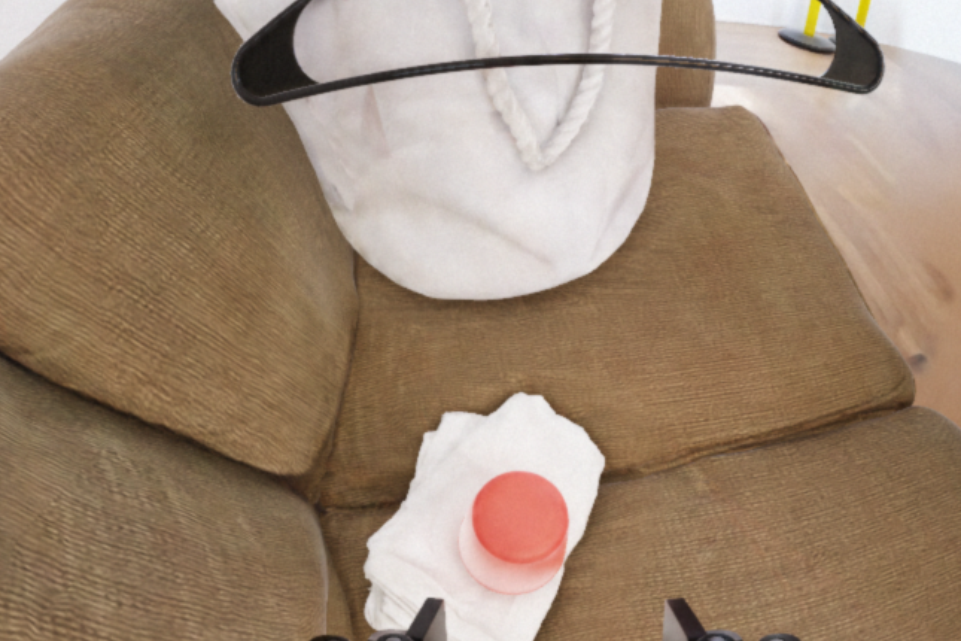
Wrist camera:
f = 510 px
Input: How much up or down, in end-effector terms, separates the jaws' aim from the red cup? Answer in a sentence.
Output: In the eye-in-hand camera, the up/down gap between the gripper's aim and the red cup is 2.0 cm up.
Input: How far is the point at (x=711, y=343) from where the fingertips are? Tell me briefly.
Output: Distance from the fingertips to the point at (x=711, y=343): 33.1 cm.
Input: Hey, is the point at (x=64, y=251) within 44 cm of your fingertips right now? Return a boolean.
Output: true
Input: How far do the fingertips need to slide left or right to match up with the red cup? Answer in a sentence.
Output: Relative to the jaws, the side-to-side position of the red cup is 2.5 cm to the left.
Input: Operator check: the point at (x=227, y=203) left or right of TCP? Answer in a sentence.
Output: The point at (x=227, y=203) is positioned to the gripper's left.
